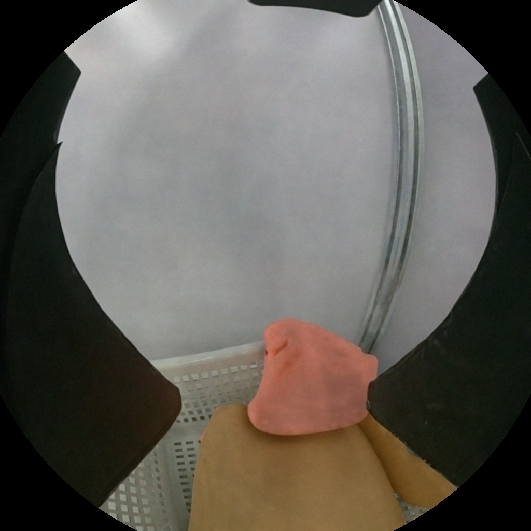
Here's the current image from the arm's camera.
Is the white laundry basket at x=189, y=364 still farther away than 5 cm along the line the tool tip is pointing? yes
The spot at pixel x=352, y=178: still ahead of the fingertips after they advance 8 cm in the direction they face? yes
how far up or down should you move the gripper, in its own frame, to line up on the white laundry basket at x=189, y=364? down by 3.1 cm
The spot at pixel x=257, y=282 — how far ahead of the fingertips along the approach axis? 19.0 cm
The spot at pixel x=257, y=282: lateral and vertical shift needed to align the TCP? left by 1.5 cm, up by 5.6 cm
